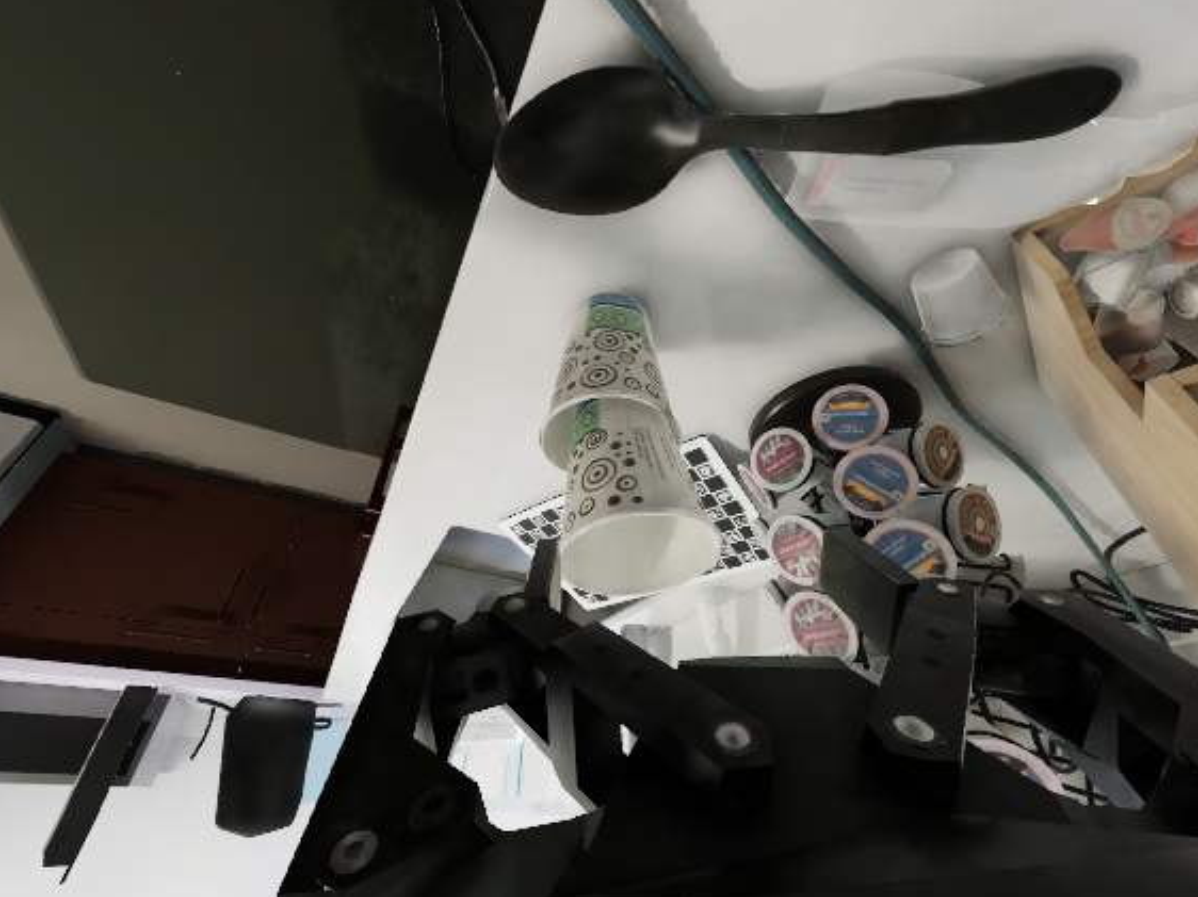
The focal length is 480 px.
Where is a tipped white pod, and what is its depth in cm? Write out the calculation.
Pixel: (953, 301)
Opposite edges: (935, 256), (978, 340)
Apparent size = √((978 − 935)² + (340 − 256)²) = 94 px
Real size ≈ 6.1 cm
Distance = focal length × real size / apparent size = 480 × 6.1 / 94 = 31.1 cm
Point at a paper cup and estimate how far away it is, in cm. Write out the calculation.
Pixel: (619, 463)
Opposite edges: (565, 496), (698, 496)
Apparent size = 698 − 565 = 133 px
Real size ≈ 7.0 cm
Distance = focal length × real size / apparent size = 480 × 7.0 / 133 = 25.3 cm
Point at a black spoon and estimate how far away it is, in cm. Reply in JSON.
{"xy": [595, 128], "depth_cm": 25.1}
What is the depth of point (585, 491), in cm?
24.4
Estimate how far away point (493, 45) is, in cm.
89.0
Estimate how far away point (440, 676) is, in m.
0.10
